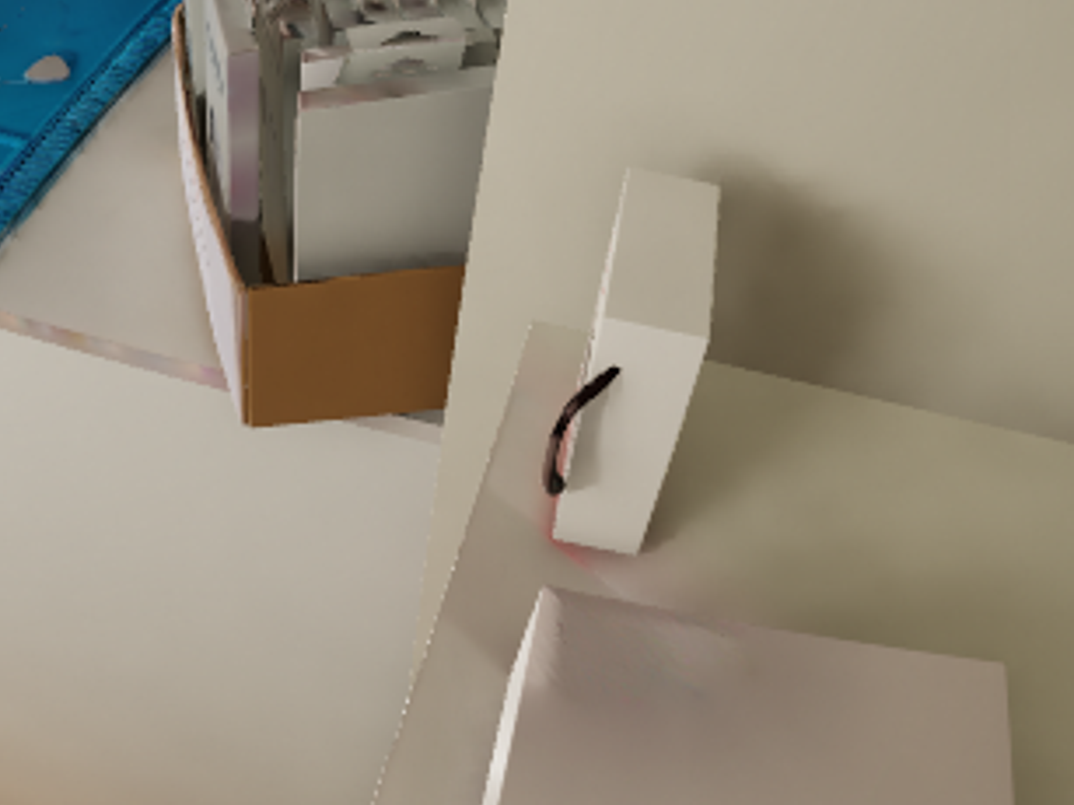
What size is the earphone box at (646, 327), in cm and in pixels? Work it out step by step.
True size: about 12.6 cm
Opposite edges: (584, 545), (690, 178)
Size in the image = sqrt((690 - 584)^2 + (545 - 178)^2) = 382 px
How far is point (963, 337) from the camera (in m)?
0.422
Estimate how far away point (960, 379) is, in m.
0.437
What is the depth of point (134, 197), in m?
0.630
